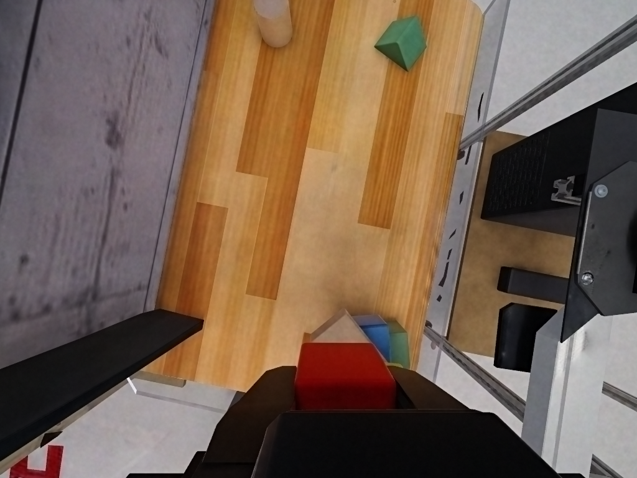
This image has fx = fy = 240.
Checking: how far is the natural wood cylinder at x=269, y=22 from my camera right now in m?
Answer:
about 0.199 m
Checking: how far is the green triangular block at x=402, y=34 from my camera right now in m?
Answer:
about 0.205 m
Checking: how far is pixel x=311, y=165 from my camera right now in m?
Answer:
about 0.224 m
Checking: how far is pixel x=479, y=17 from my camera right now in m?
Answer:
about 0.224 m
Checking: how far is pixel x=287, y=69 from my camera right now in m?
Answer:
about 0.225 m
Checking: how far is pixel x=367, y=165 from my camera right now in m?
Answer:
about 0.224 m
